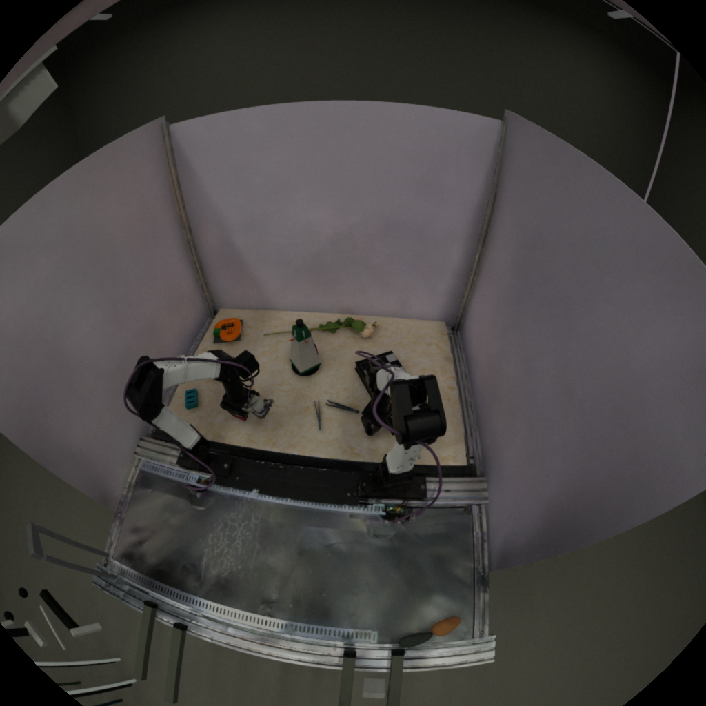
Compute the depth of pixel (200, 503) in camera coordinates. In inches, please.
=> 33.1
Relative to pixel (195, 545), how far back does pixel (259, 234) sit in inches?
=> 17.1
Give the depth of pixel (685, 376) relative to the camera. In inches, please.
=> 9.2
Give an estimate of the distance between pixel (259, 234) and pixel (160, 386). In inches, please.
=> 30.8
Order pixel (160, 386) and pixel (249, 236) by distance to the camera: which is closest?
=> pixel (160, 386)
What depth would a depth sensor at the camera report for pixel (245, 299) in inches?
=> 54.8
